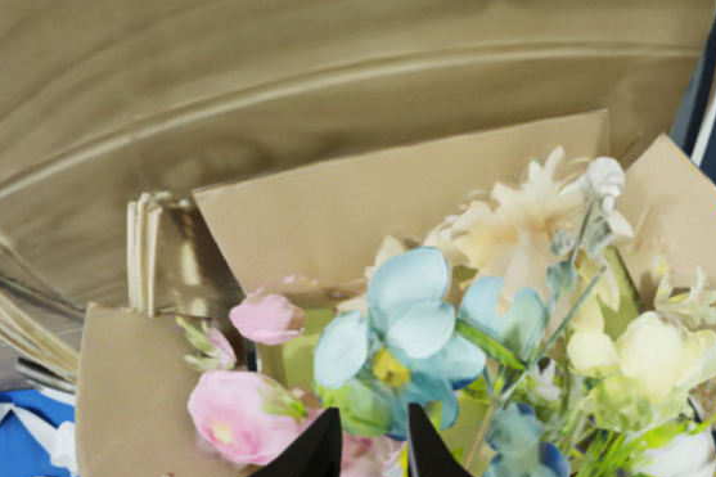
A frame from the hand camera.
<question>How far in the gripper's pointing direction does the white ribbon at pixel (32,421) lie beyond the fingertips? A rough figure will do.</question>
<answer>~7 cm</answer>
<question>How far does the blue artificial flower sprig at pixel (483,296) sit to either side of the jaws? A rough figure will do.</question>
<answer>right by 4 cm</answer>
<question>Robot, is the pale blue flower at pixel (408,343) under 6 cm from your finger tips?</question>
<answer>yes</answer>
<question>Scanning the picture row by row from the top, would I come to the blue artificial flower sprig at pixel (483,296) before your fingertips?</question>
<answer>yes</answer>
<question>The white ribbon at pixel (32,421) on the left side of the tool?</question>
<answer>yes</answer>
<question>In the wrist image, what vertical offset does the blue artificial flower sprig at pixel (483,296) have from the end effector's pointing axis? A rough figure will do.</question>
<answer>up by 1 cm</answer>
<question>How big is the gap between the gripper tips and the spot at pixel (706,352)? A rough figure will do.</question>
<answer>~12 cm</answer>
